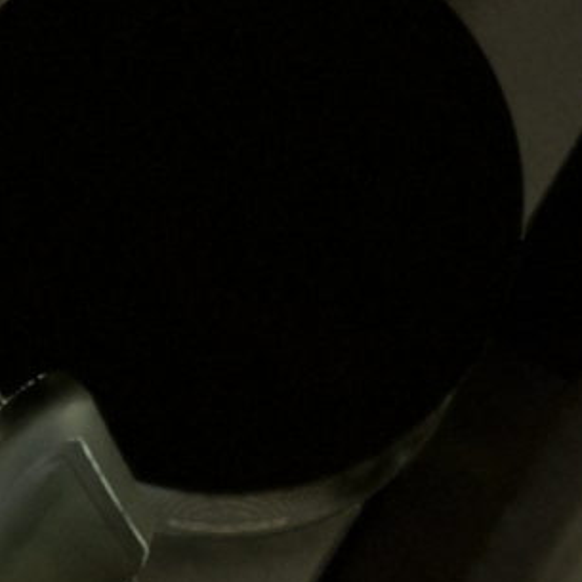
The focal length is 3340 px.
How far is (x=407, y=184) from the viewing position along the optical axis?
87.3 cm

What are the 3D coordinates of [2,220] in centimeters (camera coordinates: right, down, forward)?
(-7.5, -1.8, 87.0)

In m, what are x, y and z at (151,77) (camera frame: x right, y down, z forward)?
(-0.037, -0.056, 0.876)

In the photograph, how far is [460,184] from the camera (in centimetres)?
87.4

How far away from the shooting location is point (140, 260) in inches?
34.20

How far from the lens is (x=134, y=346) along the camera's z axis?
2.839 feet

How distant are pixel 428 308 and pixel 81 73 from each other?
4.32 inches

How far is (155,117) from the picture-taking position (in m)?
0.874

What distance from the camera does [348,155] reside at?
2.868 feet

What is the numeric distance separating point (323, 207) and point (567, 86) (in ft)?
0.635

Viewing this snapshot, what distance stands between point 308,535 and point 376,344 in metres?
0.167

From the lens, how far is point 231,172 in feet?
2.863

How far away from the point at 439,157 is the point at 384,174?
1.5cm

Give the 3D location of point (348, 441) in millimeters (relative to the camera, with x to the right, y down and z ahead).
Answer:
(15, 39, 860)

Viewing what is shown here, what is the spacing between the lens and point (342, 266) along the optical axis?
2.853 feet

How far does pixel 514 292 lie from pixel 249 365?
2.867 feet

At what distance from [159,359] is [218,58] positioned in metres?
0.081

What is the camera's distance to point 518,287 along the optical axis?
171.1cm
